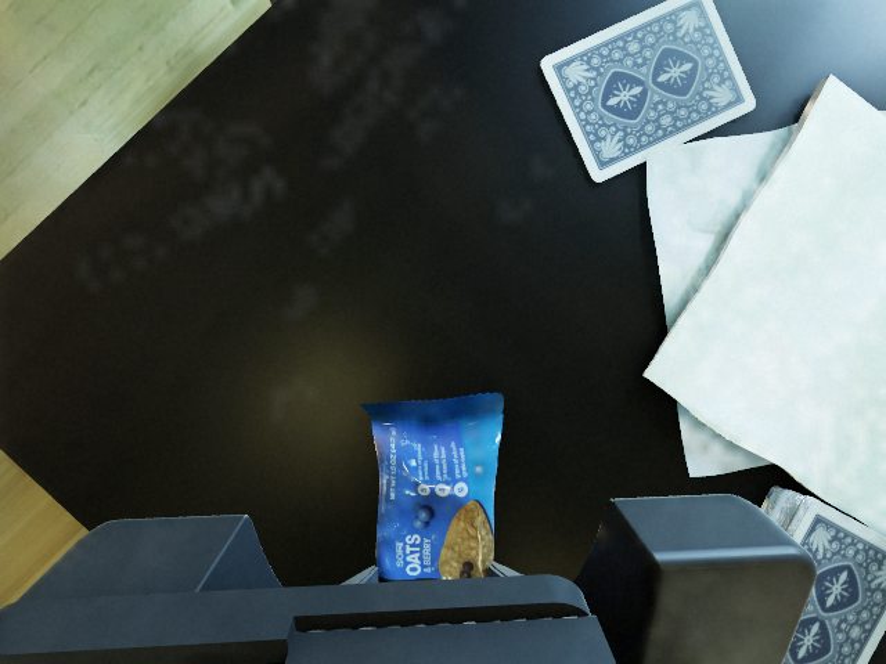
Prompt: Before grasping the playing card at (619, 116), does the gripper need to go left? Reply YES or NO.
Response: NO

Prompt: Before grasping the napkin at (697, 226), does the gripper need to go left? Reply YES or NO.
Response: NO

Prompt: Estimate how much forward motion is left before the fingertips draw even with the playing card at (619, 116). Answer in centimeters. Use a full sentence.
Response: Moving straight along its axis, the tool tip reaches the level of the playing card at (619, 116) after 9.1 cm.

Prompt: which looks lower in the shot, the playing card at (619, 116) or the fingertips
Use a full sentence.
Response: In the shot, the fingertips appear lower than the playing card at (619, 116).

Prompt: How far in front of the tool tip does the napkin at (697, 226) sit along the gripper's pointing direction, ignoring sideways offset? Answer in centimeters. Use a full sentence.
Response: Along the tool axis, the napkin at (697, 226) sits beyond the tool tip by 7.6 cm.

